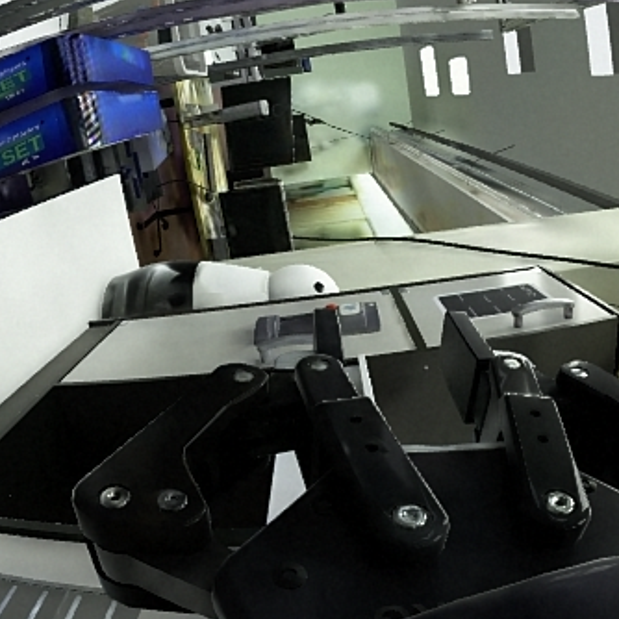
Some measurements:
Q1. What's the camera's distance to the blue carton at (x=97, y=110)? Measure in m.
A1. roughly 0.753 meters

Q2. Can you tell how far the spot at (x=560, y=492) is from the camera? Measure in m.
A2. roughly 0.073 meters

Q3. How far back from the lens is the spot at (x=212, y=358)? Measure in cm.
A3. roughly 70.4 centimeters

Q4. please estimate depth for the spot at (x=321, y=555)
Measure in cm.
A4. roughly 7.1 centimeters

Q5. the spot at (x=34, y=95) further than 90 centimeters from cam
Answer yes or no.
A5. no

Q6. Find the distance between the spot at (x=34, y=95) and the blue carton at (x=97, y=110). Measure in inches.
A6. roughly 4.5 inches

